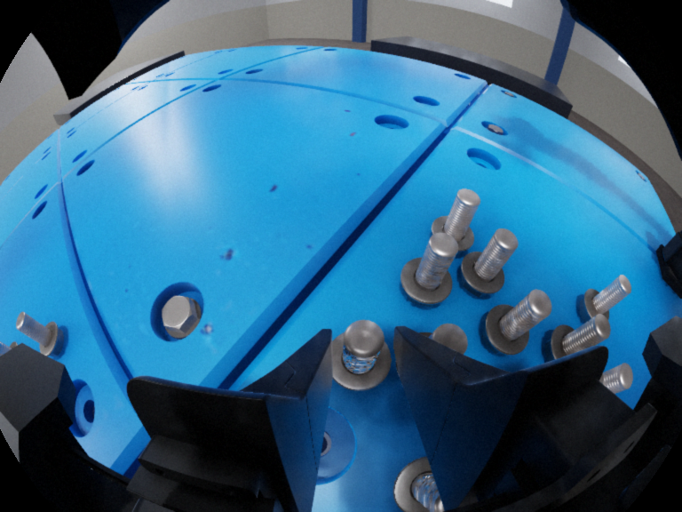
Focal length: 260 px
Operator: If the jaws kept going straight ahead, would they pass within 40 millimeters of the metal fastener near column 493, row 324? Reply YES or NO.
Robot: NO
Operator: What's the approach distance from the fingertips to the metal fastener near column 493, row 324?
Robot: Something like 24 millimeters.
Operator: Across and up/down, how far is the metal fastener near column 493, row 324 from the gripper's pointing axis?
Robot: You'd move 80 millimeters right and 11 millimeters down.
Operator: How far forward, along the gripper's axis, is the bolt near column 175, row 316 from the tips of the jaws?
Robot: Looks like 44 millimeters.
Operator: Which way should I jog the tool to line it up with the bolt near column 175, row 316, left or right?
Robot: From what I can see, left.
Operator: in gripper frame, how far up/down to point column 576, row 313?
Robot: The gripper's vertical error to point column 576, row 313, expressed in its own frame, is 19 millimeters down.
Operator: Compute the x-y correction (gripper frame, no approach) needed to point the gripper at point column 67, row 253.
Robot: The alignment correction needed for point column 67, row 253 in the tool frame is 316 millimeters left and 21 millimeters up.
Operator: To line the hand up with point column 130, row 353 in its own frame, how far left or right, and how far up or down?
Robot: To center point column 130, row 353 on the tool axis, the gripper moves 152 millimeters left and 36 millimeters down.
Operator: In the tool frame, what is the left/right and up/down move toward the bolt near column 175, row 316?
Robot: The gripper should go 121 millimeters left and 15 millimeters down.
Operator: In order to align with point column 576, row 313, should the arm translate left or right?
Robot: Right!
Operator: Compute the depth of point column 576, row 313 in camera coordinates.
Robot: Close to 146 millimeters.
